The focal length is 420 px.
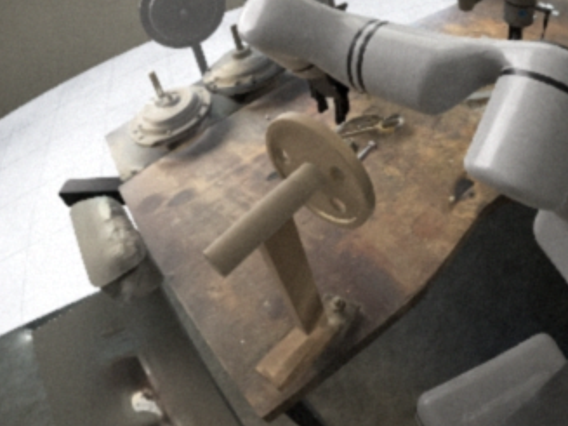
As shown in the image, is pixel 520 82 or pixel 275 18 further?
pixel 275 18

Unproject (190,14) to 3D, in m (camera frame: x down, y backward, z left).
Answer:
(-0.504, -0.979, 0.253)

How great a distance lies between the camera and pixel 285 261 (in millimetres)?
377

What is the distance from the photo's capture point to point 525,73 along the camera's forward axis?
22.9 centimetres

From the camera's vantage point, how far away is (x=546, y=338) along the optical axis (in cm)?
108.0

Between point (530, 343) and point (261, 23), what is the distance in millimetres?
1217

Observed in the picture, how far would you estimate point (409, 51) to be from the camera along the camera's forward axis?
0.953 feet

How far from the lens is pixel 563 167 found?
0.222 meters

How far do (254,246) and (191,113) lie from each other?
59.2 centimetres

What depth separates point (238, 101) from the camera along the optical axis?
93.6cm

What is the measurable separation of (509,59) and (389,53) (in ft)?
0.308

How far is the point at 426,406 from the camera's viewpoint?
41.99 inches

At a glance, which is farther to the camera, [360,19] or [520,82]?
[360,19]

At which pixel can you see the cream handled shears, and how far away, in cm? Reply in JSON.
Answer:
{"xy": [372, 117], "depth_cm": 76.3}

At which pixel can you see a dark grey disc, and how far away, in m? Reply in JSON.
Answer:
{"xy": [183, 9], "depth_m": 0.960}

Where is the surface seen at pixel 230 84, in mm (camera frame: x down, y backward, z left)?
(-281, -889, 123)

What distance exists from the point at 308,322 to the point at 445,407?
83.5 cm

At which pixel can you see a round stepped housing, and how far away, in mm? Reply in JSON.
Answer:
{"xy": [186, 105], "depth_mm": 849}

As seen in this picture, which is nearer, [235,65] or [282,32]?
[282,32]

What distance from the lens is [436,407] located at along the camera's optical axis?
1048 millimetres
